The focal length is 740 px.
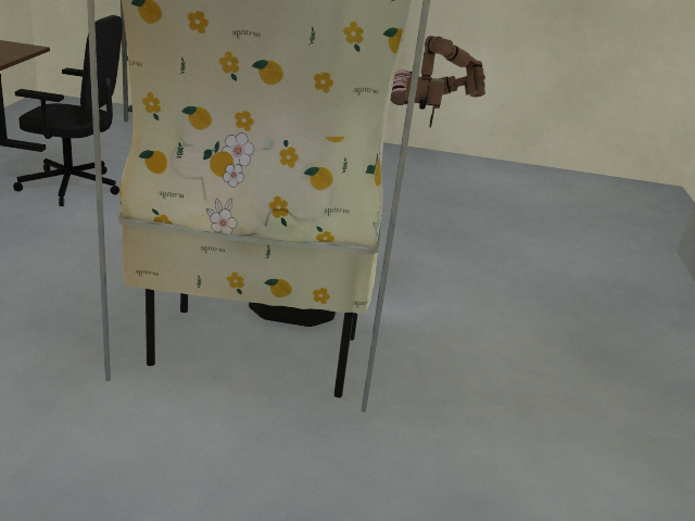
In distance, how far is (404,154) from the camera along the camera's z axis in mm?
2589

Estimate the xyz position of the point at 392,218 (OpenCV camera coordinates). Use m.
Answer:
(0.166, -0.154, 2.703)

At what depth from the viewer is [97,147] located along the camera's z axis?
263.2 cm

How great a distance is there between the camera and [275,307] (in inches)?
145.54

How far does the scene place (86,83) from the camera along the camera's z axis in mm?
4252

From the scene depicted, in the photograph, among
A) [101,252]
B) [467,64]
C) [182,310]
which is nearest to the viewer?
[101,252]

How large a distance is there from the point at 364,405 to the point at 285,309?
792 mm

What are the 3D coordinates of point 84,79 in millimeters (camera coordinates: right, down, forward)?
(-1521, -1044, 4245)

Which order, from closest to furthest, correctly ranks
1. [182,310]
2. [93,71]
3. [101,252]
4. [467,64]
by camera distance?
[93,71], [101,252], [467,64], [182,310]

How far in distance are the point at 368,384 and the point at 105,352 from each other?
109.6cm

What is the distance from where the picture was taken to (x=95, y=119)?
258.6 cm

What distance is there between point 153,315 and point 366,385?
950 mm

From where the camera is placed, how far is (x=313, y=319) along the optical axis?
3636 mm

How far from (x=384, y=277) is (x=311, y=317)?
0.923 metres

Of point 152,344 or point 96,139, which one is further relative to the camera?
point 152,344

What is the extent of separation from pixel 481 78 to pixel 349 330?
118.3 cm

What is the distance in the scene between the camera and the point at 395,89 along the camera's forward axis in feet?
10.509

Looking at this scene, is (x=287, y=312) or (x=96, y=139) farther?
(x=287, y=312)

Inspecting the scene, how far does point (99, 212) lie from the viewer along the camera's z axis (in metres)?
2.749

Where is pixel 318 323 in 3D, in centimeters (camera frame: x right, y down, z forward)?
(-14.3, 31.5, 364.4)

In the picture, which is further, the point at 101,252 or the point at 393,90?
the point at 393,90

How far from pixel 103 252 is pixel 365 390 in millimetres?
1187

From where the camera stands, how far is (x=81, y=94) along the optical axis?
4.290 meters
